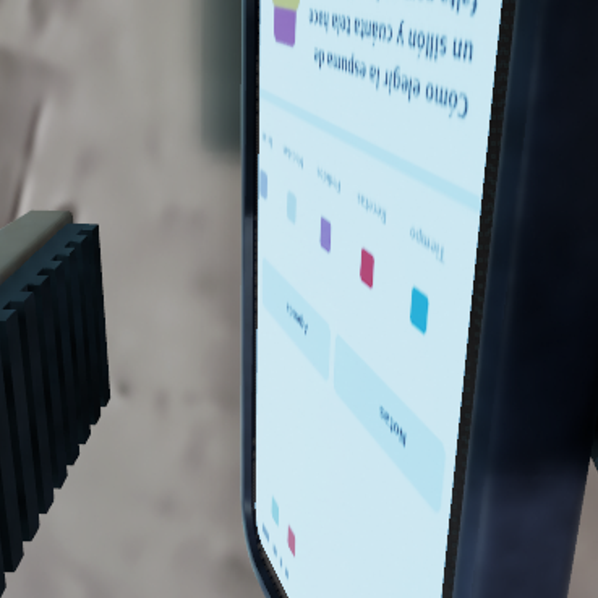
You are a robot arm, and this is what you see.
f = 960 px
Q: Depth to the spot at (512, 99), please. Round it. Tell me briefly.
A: It's about 3 in away.
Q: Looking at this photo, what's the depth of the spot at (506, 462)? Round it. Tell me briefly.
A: Close to 3 in.
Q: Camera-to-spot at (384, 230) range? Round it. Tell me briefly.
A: Close to 4 in.
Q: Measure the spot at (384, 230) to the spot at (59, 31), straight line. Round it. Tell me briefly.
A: ~4 in
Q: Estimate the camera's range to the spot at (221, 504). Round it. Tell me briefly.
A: 7 in, roughly.
